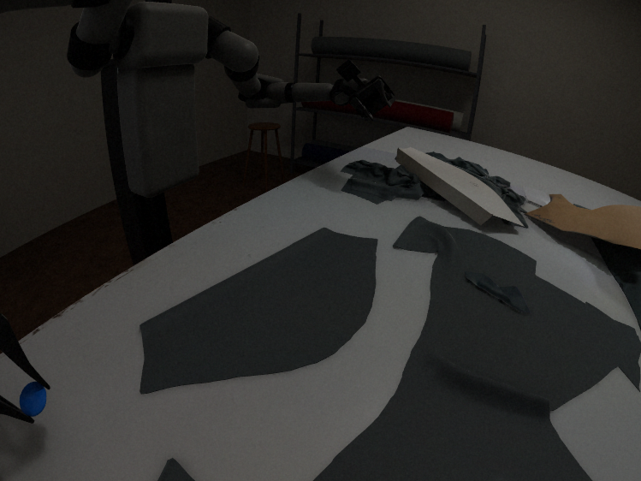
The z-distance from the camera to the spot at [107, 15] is 34.1 cm.
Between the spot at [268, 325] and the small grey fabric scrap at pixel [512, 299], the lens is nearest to the spot at [268, 325].
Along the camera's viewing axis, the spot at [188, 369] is 29.3 cm out.
